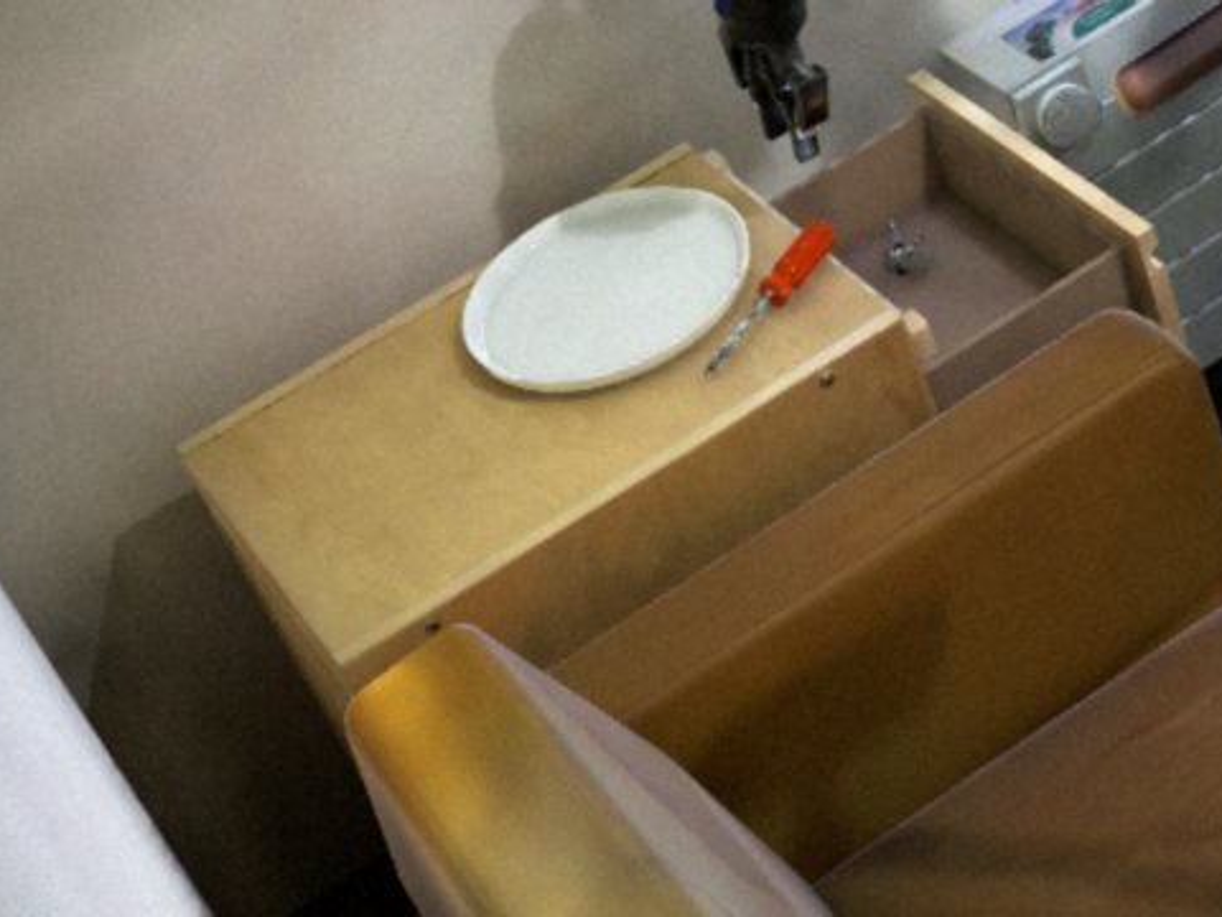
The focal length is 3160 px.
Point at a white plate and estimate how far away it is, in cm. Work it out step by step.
Position in the image: (604, 253)
Opposite edges: (473, 356), (742, 221)
Span in pixels = √((742 - 473)² + (356 - 221)²) = 301 px
Physical span ≈ 26.2 cm
Depth = focal length · physical span / span in pixels = 3160 · 26.2 / 301 = 275.1 cm
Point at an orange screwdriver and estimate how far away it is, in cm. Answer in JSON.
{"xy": [818, 238], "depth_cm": 268.2}
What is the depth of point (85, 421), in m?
2.850
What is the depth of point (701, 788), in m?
2.442
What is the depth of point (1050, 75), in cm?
303.4
